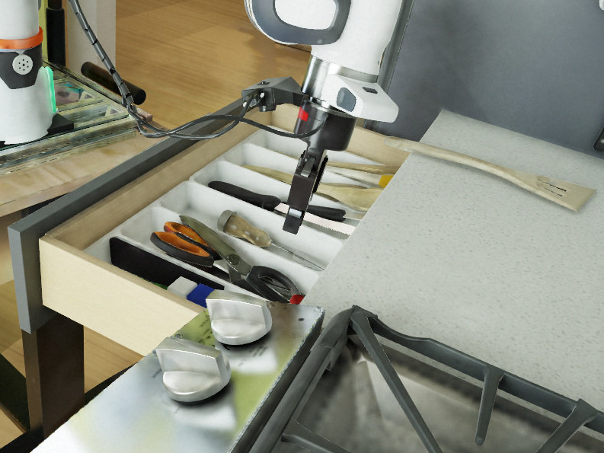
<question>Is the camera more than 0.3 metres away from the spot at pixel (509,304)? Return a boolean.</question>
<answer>true</answer>
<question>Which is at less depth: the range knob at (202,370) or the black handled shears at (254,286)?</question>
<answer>the range knob</answer>
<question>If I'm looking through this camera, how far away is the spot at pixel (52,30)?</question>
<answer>~1.180 metres</answer>
